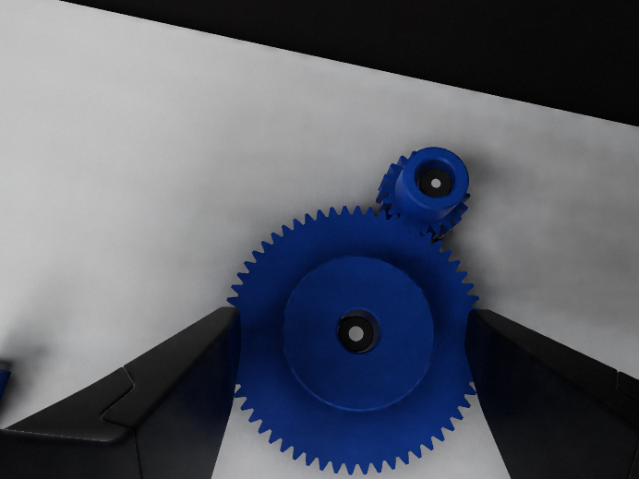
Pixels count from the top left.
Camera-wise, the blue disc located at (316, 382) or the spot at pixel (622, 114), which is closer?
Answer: the blue disc located at (316, 382)
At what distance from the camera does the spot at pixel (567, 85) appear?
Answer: 15.0 centimetres
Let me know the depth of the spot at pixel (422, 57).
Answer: 15.1 centimetres
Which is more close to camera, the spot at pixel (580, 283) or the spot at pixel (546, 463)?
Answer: the spot at pixel (546, 463)
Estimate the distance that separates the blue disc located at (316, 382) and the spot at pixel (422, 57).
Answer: 10.3 centimetres
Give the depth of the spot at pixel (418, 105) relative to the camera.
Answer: 14.0 centimetres
